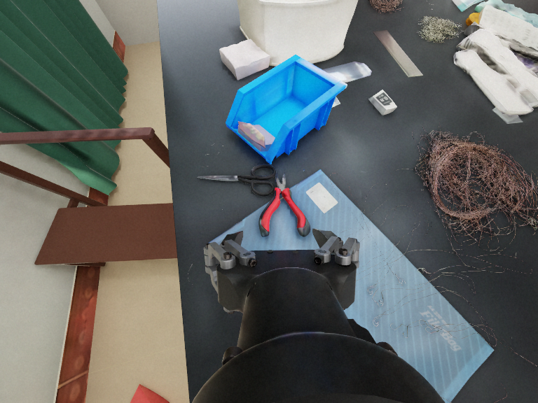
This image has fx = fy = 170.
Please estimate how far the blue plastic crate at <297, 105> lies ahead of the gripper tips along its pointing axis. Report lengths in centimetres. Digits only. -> 19.0
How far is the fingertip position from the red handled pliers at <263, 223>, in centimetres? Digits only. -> 4.7
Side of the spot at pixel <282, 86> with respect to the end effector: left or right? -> right
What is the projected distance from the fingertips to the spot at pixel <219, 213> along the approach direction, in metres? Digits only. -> 0.069
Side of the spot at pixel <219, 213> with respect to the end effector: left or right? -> left
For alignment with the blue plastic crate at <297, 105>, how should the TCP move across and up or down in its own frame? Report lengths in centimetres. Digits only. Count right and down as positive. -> [5.2, -22.8]
